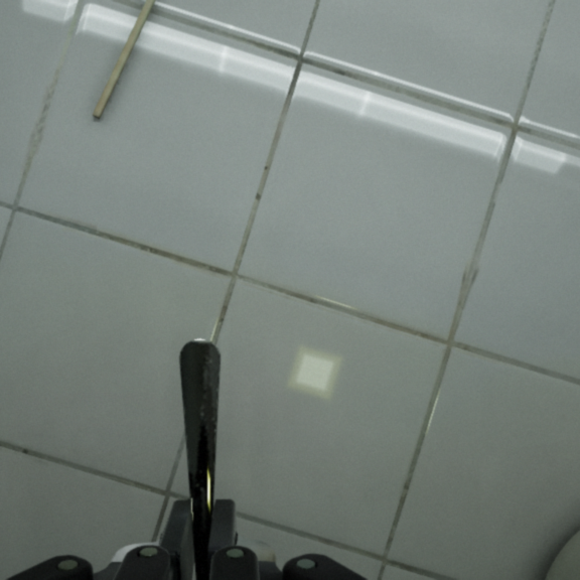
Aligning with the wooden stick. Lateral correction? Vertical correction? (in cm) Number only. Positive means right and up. [-3.9, 20.4]
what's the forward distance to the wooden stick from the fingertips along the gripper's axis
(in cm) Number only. 8.7
